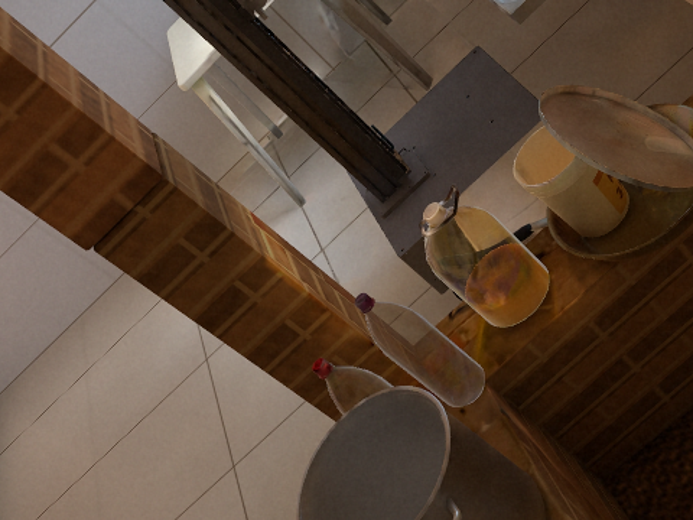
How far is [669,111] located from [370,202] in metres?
1.184

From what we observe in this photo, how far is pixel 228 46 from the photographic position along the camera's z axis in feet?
8.744

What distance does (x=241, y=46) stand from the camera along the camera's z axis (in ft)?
8.773

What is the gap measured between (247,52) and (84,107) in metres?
1.076

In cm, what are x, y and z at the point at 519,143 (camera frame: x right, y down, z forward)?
(40.7, -27.4, 245.4)

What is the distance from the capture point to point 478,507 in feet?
5.353

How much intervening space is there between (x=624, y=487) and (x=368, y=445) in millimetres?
719

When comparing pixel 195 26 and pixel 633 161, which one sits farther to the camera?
pixel 195 26

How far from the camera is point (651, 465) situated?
2.241 meters

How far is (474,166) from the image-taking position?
2.841 meters

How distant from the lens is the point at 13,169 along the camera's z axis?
5.424 feet

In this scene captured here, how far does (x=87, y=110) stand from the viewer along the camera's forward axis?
166.2 centimetres

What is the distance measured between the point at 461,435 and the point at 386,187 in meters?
1.419

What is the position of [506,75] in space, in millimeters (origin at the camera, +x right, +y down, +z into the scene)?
(459, -530, 2992)

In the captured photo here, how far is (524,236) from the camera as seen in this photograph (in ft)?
7.008

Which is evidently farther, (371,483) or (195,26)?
(195,26)

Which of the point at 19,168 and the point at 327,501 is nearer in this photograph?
the point at 19,168
